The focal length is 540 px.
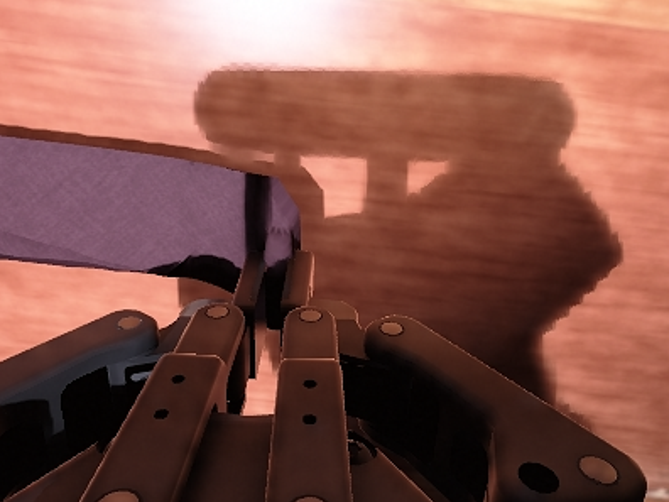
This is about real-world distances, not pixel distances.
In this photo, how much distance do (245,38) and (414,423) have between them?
0.145 m

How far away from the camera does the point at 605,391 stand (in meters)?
0.251

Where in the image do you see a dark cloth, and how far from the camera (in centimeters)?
(122, 230), 17.4 centimeters

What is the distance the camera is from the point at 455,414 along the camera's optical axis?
10.2 cm

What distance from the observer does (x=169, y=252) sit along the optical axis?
17.7 cm

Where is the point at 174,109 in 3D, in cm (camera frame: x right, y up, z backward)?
(-6.1, 5.4, -20.3)

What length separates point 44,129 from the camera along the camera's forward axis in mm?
206

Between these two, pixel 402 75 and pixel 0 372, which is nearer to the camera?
pixel 0 372

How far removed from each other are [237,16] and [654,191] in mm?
175

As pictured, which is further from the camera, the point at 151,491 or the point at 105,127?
the point at 105,127

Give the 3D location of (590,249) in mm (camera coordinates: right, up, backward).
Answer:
(106, 1, -224)

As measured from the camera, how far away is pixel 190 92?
200 millimetres

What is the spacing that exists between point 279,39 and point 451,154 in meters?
0.078

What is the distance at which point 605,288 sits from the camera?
0.231m

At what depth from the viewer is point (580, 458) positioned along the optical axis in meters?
0.086

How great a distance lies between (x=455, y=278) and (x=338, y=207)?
5.9 cm

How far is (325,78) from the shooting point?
0.651ft

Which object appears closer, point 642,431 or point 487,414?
point 487,414
